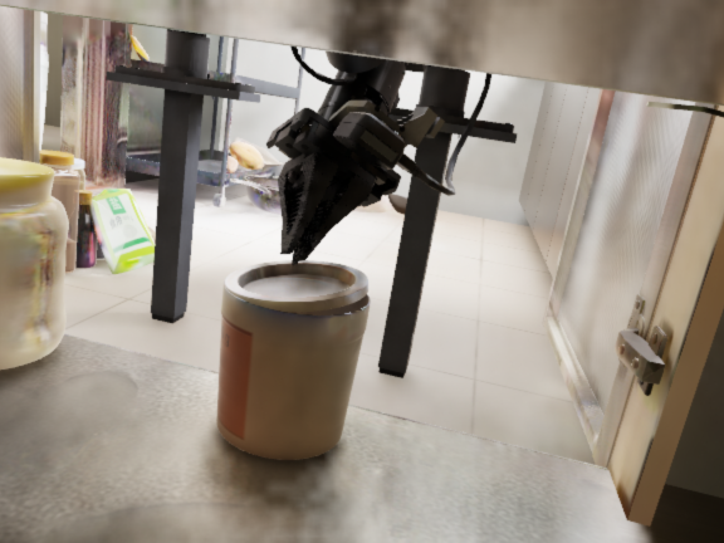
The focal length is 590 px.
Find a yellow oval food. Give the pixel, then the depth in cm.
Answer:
(236, 150), 207.0 cm

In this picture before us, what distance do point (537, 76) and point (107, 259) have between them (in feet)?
3.194

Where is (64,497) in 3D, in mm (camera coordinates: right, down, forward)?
(-181, 137, 356)

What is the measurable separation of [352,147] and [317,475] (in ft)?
0.774

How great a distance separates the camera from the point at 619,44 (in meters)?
0.210

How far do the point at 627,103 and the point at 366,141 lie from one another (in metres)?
0.457

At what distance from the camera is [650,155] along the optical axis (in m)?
0.595

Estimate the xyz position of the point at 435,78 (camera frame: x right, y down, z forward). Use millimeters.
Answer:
(95, -252, 779)

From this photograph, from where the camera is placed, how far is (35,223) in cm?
46.8

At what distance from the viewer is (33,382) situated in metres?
0.477

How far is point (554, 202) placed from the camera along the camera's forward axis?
54.84 inches

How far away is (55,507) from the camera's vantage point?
1.138ft

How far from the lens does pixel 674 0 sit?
14.1cm

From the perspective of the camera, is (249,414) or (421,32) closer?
(421,32)

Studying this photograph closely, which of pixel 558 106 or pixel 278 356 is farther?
pixel 558 106

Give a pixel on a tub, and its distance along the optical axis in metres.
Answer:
(288, 411), 0.417 metres

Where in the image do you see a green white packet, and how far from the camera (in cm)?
[120, 206], 119.4 cm

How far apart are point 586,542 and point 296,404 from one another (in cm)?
21.4

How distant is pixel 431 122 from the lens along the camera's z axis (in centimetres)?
43.5

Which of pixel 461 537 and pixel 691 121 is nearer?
pixel 461 537
